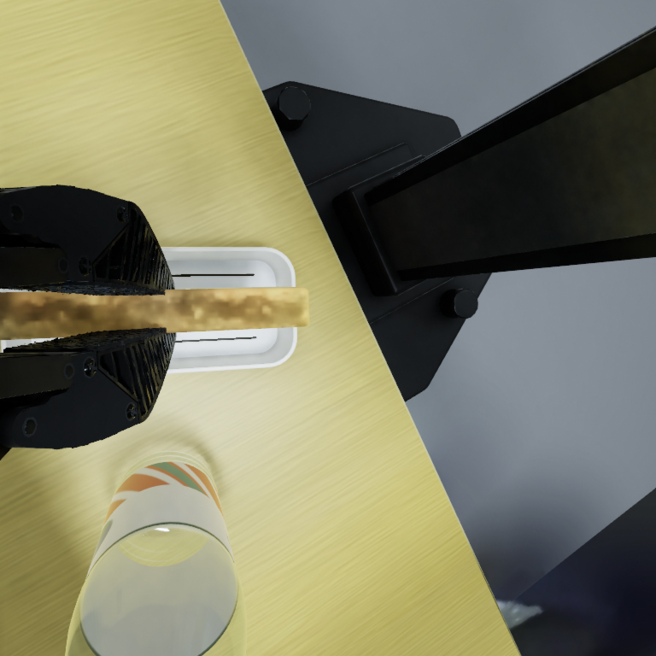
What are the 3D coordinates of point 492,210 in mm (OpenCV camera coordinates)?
(163, -117, 488)

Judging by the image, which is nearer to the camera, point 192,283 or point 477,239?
point 192,283

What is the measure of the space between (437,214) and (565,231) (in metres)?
0.18

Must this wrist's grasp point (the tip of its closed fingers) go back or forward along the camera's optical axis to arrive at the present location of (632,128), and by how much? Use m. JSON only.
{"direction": "forward", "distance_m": 0.129}

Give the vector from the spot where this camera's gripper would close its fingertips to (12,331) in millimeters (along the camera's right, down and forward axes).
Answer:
(-38, 8, -36)

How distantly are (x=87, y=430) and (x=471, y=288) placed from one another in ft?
2.84

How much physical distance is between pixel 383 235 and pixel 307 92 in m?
0.29

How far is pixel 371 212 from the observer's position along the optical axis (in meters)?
0.73

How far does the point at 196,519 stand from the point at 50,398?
0.425 feet

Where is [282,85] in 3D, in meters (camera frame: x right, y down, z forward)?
(-0.074, -0.391, 0.794)

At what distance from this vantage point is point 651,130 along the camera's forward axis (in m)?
0.32

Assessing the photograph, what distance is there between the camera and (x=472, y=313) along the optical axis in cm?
86.4

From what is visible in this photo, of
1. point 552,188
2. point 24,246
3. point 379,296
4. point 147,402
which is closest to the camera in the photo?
point 24,246

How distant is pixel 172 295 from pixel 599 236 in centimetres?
35.1

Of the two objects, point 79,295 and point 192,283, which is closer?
point 79,295

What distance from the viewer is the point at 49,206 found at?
0.11 m

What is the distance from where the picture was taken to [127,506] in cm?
23.8

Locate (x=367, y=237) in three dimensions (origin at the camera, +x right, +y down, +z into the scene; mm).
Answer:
(60, -135, 739)

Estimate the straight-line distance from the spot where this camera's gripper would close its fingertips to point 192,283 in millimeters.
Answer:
127

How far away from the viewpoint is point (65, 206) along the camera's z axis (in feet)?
0.39

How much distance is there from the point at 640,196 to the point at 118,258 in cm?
35.2

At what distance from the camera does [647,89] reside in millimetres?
307

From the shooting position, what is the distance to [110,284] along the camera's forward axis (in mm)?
136

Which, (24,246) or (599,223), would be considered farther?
(599,223)

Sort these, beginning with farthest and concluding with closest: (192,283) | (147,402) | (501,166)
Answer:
(501,166), (192,283), (147,402)

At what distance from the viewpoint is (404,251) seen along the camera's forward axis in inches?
27.28

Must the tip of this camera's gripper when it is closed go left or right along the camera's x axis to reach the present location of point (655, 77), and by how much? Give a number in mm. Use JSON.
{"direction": "right", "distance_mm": 265}
